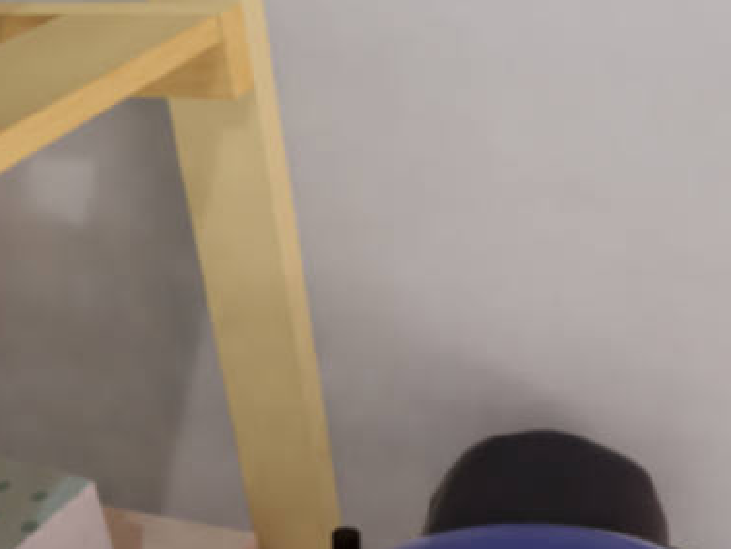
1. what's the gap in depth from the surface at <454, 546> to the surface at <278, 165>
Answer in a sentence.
The depth gap between the surface at <454, 546> and the farther surface at <278, 165> is 11.0 centimeters.
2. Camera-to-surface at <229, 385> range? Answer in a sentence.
From the viewpoint of this photo, the surface at <229, 385> is 62.6 centimeters away.
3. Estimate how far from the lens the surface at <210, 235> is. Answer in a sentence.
In camera coordinates, the surface at <210, 235> has a depth of 58.5 centimeters.
